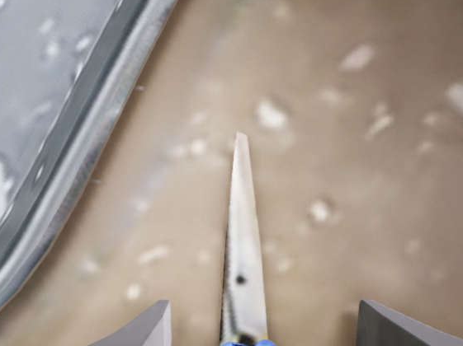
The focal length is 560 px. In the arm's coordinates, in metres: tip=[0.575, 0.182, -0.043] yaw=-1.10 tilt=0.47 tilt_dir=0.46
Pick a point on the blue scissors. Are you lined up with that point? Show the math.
Blue scissors: at (244, 245)
Going straight down, the gripper lands at: (262, 320)
Error right in the picture ≈ -0.005 m
Error up in the picture ≈ 0.019 m
Picture right, in the arm's axes = (cos(yaw), sin(yaw)) = (cos(-1.10), sin(-1.10)) = (0.454, -0.891)
Picture up, in the arm's axes = (-sin(yaw), cos(yaw)) = (0.891, 0.454)
Move = error right × picture right + error up × picture up = -0.005 × (0.454, -0.891) + 0.019 × (0.891, 0.454) = (0.015, 0.013) m
Target = tip + move = (0.575, 0.182) + (0.015, 0.013) = (0.590, 0.195) m
Length of the move = √(0.015² + 0.013²) = 0.01985 m
Lined up (within 0.02 m)? 0.01985 < 0.02, so yes
